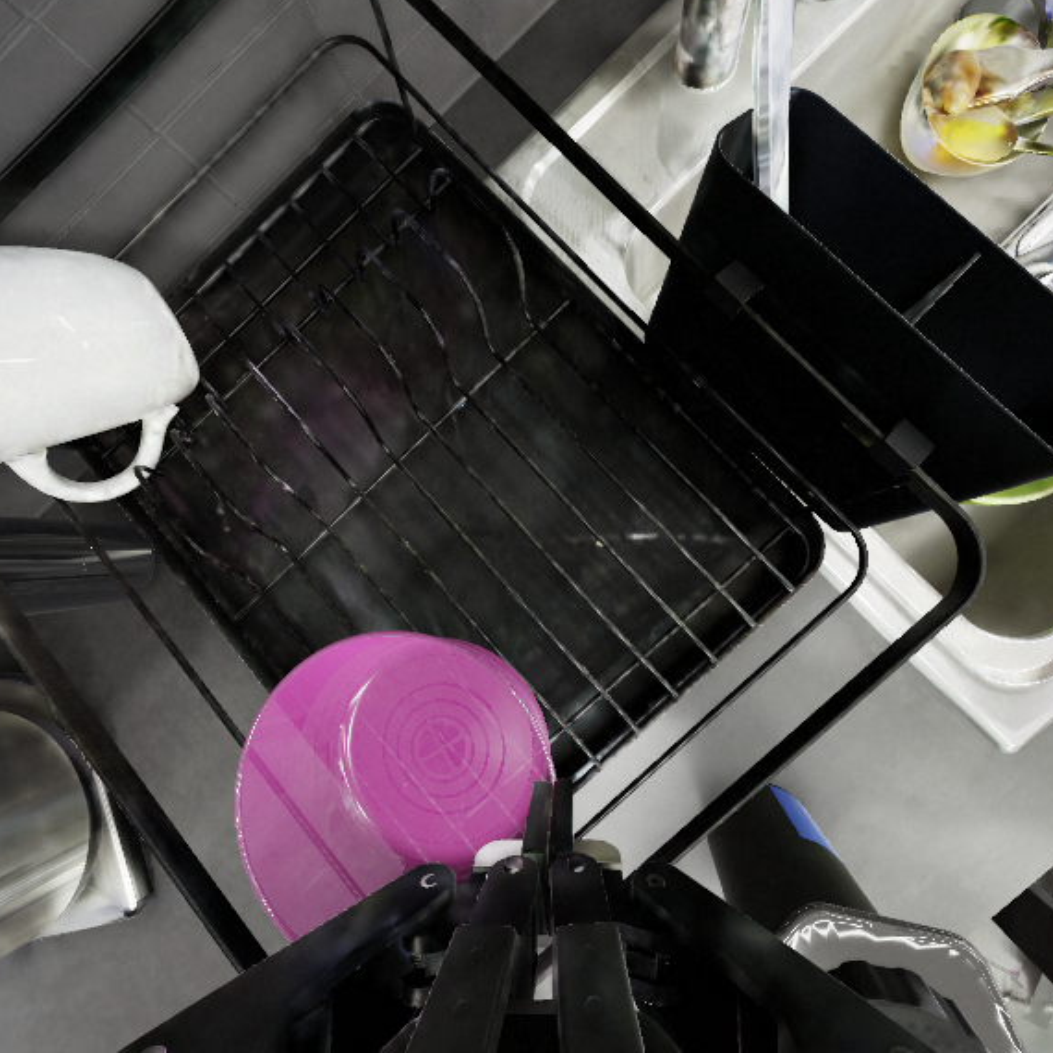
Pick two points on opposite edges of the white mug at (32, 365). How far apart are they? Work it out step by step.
Real span ≈ 10.8 cm
Endpoints: (32, 247), (32, 485)
Apparent span = 485 − 247 = 238 px
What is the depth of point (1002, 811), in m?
0.254
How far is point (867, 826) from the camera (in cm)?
26.1
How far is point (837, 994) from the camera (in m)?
0.074
